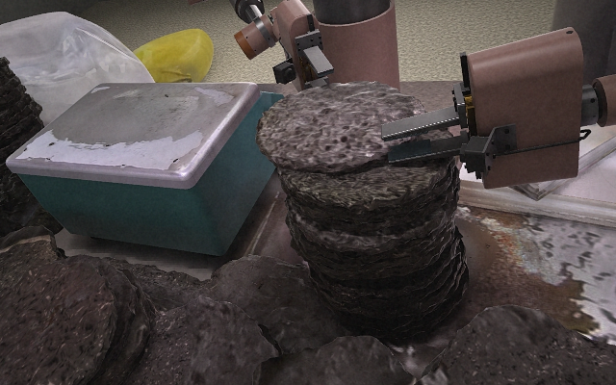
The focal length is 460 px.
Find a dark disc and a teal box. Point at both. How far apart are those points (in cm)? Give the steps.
Dark disc: pixel (345, 138), depth ~ 50.2 cm
Teal box: pixel (197, 192), depth ~ 59.4 cm
Difference in the image plane ~ 19.3 cm
Depth difference = 59.4 - 50.2 = 9.2 cm
Distance = sqrt(difference in the image plane**2 + depth difference**2) = sqrt(19.3**2 + 9.2**2) = 21.4 cm
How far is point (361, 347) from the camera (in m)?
0.45
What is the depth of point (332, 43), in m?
0.93
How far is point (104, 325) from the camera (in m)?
0.46
